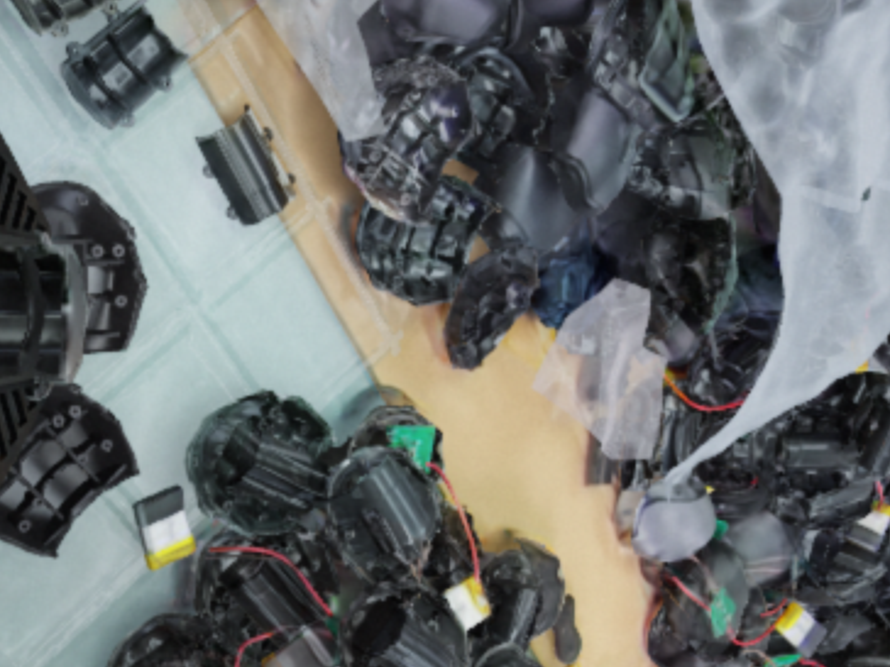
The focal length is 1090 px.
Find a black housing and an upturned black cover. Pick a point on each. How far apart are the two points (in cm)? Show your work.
Black housing: pixel (414, 120), depth ~ 41.7 cm
Upturned black cover: pixel (94, 79), depth ~ 35.6 cm
Offset in the image plane ~ 10.4 cm
Depth offset = 41.7 - 35.6 = 6.1 cm
Distance = sqrt(offset in the image plane**2 + depth offset**2) = sqrt(10.4**2 + 6.1**2) = 12.1 cm
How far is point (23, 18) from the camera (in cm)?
33.7
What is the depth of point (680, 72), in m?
0.398
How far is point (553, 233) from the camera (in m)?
0.480
